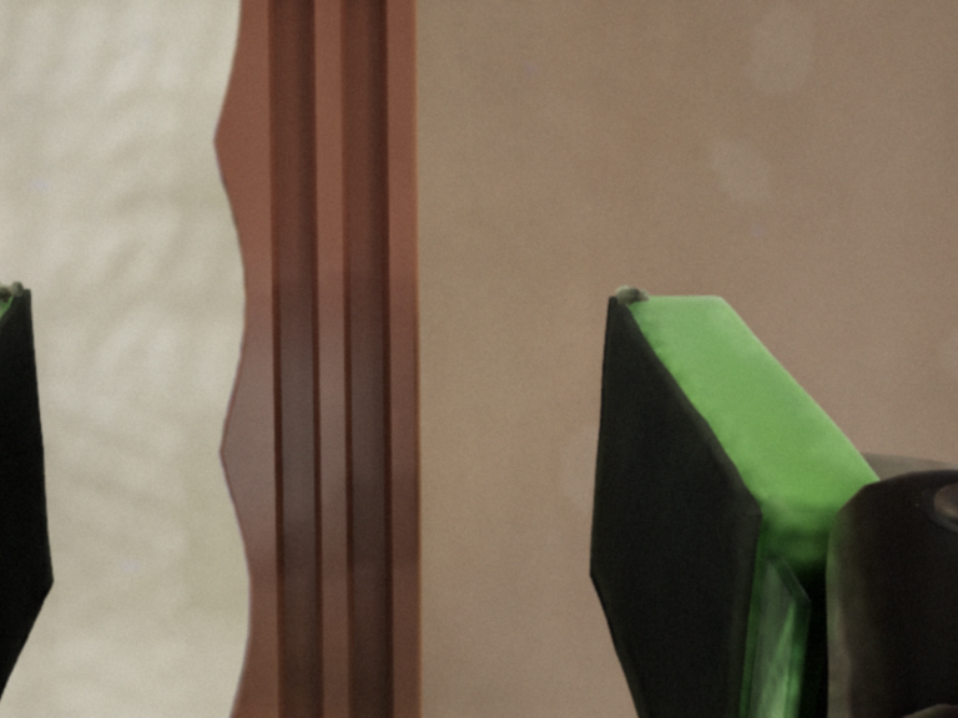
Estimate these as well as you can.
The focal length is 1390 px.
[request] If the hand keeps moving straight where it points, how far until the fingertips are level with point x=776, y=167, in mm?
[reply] 223 mm
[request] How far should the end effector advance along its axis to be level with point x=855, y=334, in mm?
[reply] 213 mm
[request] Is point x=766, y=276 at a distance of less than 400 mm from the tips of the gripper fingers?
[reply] Yes
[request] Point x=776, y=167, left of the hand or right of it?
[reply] Right
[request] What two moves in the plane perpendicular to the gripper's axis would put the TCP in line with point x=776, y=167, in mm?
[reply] 103 mm right / 22 mm down
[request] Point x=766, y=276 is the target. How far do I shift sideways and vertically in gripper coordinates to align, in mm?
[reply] 101 mm right / 47 mm down
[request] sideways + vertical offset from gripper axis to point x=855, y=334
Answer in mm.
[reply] 122 mm right / 60 mm down
